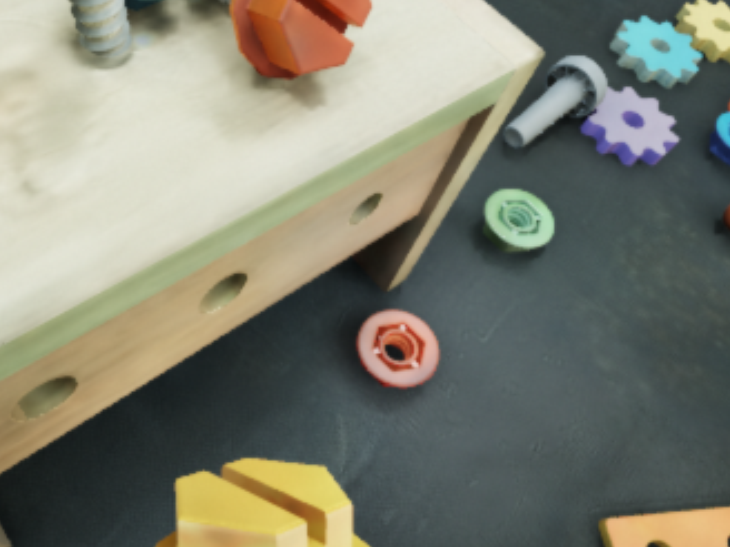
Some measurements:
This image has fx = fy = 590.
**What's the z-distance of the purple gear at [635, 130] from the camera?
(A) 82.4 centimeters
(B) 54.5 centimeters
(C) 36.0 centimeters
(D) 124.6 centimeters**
(C) 36.0 centimeters

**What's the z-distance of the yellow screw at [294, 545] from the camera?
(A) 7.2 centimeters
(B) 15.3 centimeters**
(A) 7.2 centimeters

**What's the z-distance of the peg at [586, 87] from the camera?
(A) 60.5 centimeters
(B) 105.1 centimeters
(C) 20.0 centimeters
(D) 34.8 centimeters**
(D) 34.8 centimeters

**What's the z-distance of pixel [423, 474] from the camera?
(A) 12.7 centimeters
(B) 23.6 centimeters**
(B) 23.6 centimeters

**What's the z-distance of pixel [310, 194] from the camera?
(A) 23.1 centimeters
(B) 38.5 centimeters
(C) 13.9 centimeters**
(C) 13.9 centimeters

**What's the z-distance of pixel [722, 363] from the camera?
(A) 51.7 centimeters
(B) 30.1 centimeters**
(B) 30.1 centimeters

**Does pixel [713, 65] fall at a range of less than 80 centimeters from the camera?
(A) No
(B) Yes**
(B) Yes

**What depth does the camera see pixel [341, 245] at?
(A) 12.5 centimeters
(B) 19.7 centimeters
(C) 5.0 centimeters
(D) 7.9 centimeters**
(B) 19.7 centimeters

